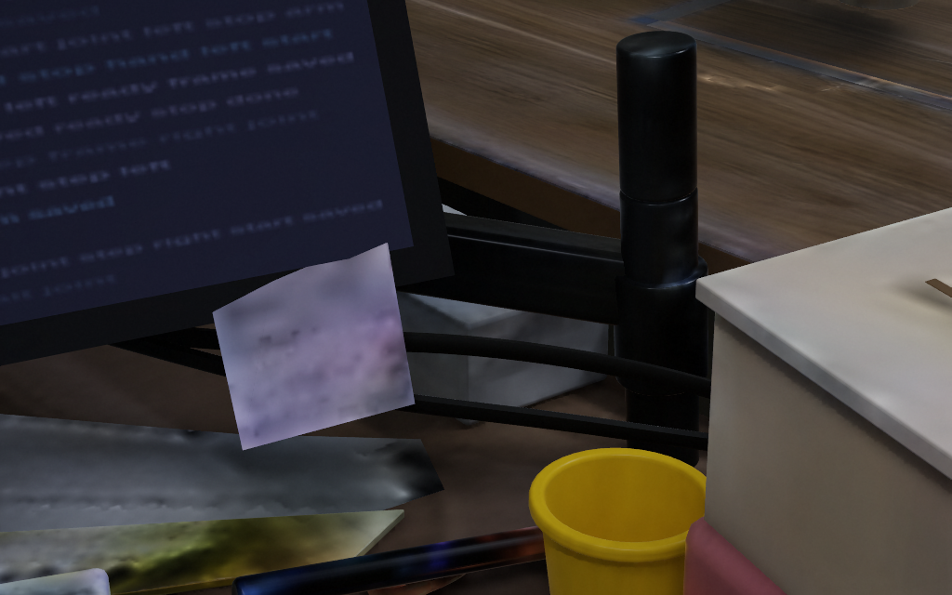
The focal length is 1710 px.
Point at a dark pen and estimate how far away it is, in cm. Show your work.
Pixel: (352, 575)
Edge pixels: (385, 551), (391, 586)
Size in the image = √((391 - 385)² + (586 - 551)²) = 36 px
Actual size ≈ 1.5 cm
Depth = focal length · actual size / size in the image = 1710 · 1.5 / 36 = 71.2 cm
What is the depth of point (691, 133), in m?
0.760
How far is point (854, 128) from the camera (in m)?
1.005
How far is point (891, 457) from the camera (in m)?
0.537
